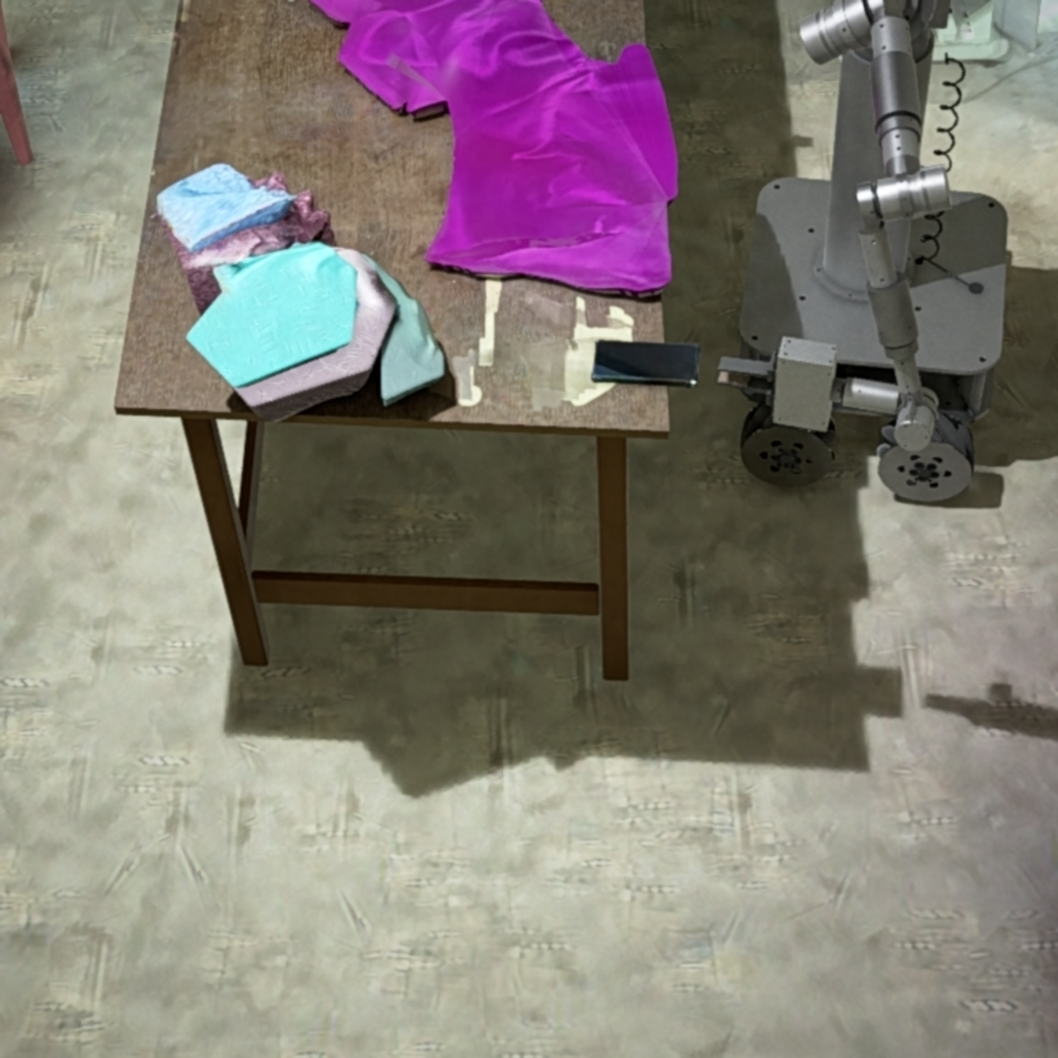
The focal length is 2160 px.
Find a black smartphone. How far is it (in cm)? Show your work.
Position in the image: (646, 361)
Opposite edges: (593, 360), (698, 366)
Apparent size = √((698 - 593)² + (366 - 360)²) = 105 px
Physical size ≈ 16.1 cm
Distance from the camera = focal length · physical size / apparent size = 2160 · 16.1 / 105 = 331.2 cm
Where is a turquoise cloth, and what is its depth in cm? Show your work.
Position in the image: (265, 331)
Opposite edges: (191, 343), (357, 275)
Apparent size = √((357 - 191)² + (343 - 275)²) = 179 px
Physical size ≈ 27.4 cm
Distance from the camera = focal length · physical size / apparent size = 2160 · 27.4 / 179 = 330.6 cm
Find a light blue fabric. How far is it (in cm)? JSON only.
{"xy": [204, 199], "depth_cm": 340.1}
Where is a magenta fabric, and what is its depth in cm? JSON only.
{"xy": [583, 212], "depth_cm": 353.2}
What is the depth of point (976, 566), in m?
4.077
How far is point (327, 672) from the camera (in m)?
3.987
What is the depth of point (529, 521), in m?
4.191
